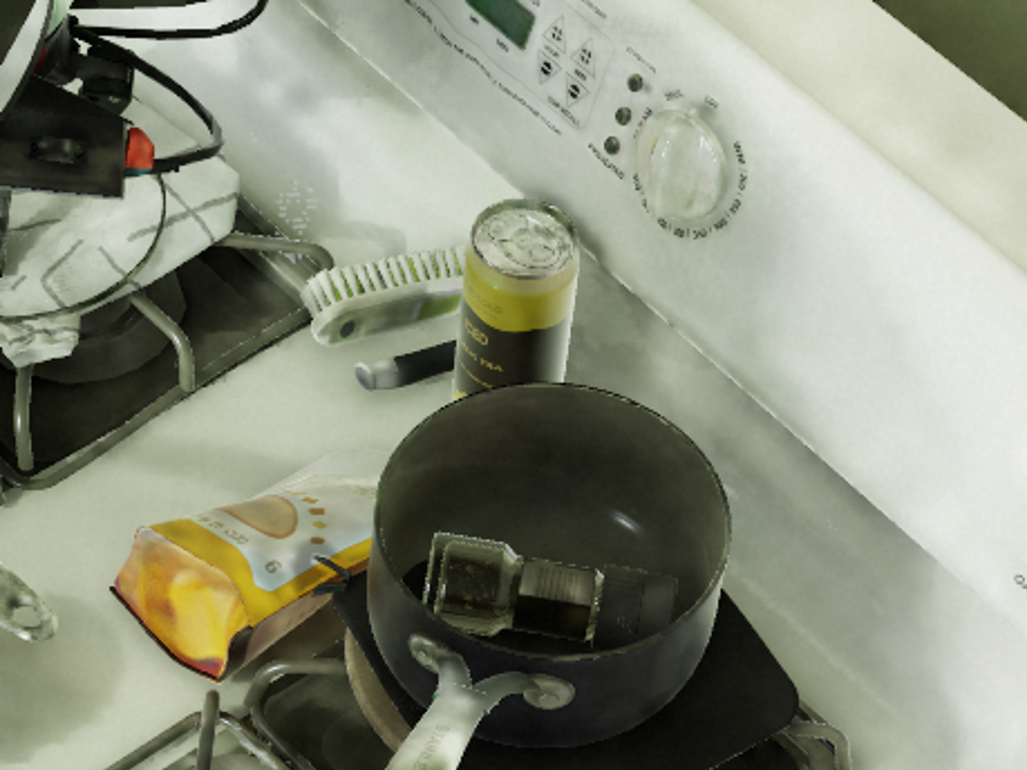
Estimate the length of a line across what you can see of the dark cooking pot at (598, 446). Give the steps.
True size ≈ 14.9 cm
Edges: (373, 636), (693, 673)
Size in the image = √((693 − 373)² + (673 − 636)²) = 322 px
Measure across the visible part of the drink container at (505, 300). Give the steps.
True size ≈ 5.5 cm
Edges: (461, 296), (572, 307)
Size in the image = √((572 − 461)² + (307 − 296)²) = 112 px
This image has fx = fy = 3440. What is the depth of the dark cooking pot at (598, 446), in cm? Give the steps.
Distance from the camera = focal length × true size ÷ size in the image = 3440 × 14.9 ÷ 322 = 159.2 cm
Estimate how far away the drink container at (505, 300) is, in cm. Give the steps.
Distance from the camera = focal length × true size ÷ size in the image = 3440 × 5.5 ÷ 112 = 168.9 cm
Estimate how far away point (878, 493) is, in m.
1.610
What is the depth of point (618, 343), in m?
1.789
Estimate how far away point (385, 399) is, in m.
1.795
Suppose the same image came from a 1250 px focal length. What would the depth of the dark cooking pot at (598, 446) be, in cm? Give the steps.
Distance from the camera = focal length × true size ÷ size in the image = 1250 × 14.9 ÷ 322 = 57.8 cm
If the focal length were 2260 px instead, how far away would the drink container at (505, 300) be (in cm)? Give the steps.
Distance from the camera = focal length × true size ÷ size in the image = 2260 × 5.5 ÷ 112 = 111.0 cm
